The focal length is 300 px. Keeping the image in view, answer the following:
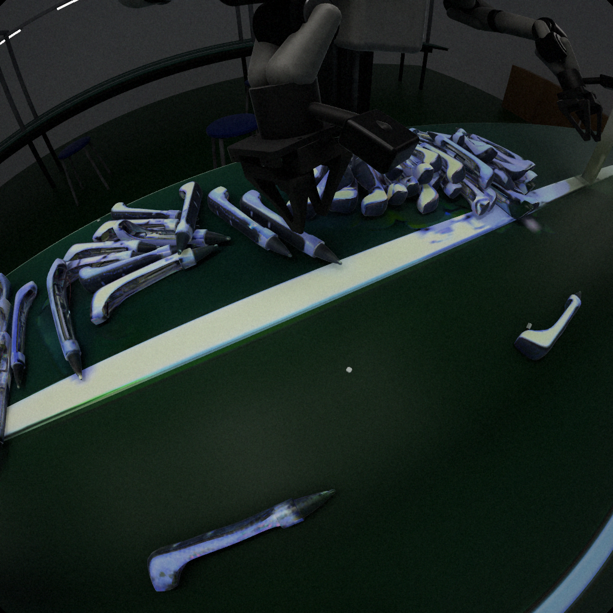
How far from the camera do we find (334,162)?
247mm

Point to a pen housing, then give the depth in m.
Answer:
(482, 204), 0.368 m

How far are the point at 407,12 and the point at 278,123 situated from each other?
0.45 m

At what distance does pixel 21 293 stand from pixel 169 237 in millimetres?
272

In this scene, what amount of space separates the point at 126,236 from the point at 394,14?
57.6 centimetres

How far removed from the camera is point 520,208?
0.37 metres

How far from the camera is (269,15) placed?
0.15 meters

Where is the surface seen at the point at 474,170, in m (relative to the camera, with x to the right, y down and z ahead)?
(0.291, -0.235, 0.418)

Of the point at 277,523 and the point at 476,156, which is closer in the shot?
the point at 277,523

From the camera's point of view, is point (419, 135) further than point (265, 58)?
Yes

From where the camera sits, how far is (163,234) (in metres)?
0.37

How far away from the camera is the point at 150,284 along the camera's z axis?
33.2 centimetres

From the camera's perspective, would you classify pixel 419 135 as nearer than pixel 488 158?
No

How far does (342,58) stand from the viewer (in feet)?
1.51

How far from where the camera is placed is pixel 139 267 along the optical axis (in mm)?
332

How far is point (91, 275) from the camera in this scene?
1.027 ft

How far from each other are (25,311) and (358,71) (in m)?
0.78

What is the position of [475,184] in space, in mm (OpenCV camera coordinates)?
(286, -207, 415)
